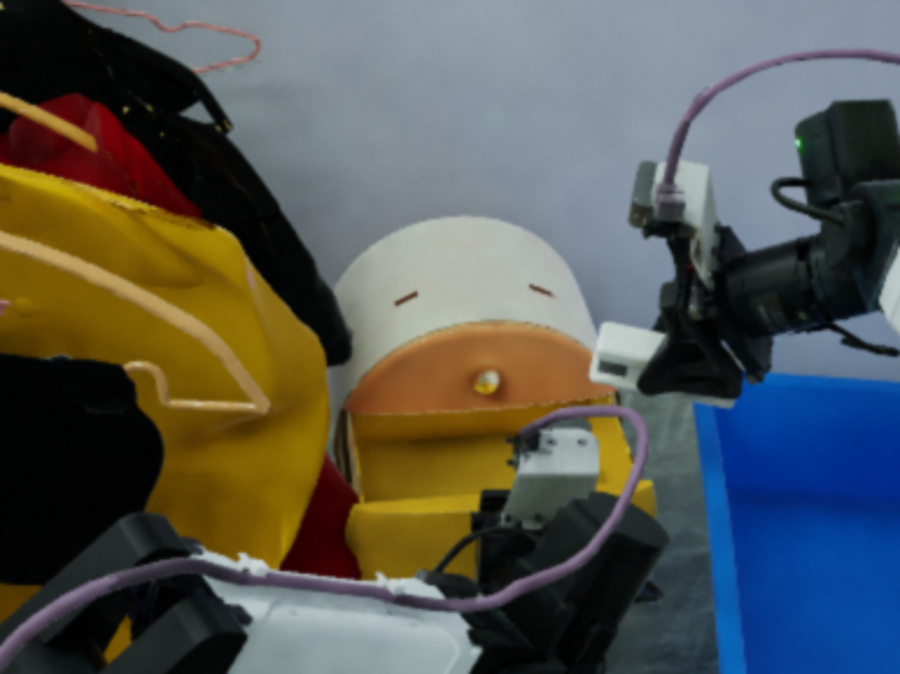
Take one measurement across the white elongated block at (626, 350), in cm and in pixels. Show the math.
Real size ≈ 4.6 cm
Edge pixels: (619, 386), (632, 326)
Size in the image = √((632 − 619)² + (386 − 326)²) = 61 px
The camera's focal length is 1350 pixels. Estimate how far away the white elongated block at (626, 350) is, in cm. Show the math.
Depth = focal length × real size / size in the image = 1350 × 4.6 / 61 = 101.8 cm
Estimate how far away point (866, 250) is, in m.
0.757
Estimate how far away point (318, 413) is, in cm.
94.0
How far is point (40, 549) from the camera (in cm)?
84.0
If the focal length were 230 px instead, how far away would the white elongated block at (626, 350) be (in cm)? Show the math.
Depth = focal length × real size / size in the image = 230 × 4.6 / 61 = 17.3 cm
